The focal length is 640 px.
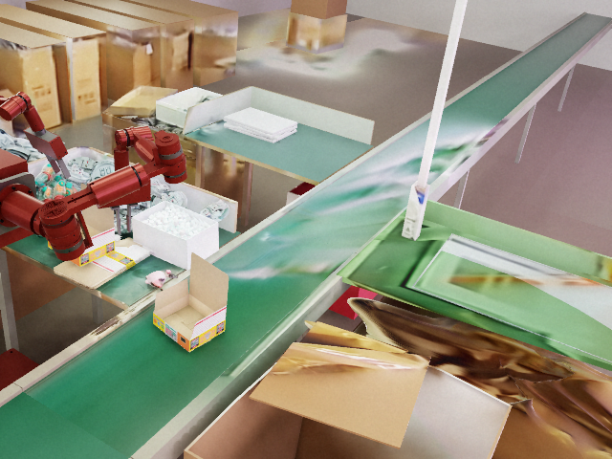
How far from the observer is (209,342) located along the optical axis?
1.883 m

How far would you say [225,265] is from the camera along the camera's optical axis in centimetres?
225.9

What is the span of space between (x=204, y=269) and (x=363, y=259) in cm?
70.2

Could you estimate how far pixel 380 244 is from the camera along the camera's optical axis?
249.7 centimetres

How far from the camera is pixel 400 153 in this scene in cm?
340.6

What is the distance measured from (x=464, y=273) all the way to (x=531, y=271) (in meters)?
0.278

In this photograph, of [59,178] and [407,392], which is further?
[59,178]

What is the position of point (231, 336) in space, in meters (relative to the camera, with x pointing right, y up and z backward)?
(-0.224, -0.322, -1.921)

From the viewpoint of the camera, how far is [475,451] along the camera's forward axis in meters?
1.915

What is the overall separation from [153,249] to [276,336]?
0.588 meters

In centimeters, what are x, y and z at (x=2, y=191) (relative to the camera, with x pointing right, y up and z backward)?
(-76.9, 9.6, -160.9)

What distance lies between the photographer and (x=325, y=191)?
2.885m

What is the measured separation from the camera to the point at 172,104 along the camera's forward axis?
3.847 meters

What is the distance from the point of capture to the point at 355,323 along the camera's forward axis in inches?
128.31

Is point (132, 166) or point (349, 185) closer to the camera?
point (132, 166)

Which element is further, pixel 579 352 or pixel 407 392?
pixel 579 352

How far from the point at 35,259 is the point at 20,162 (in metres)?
0.547
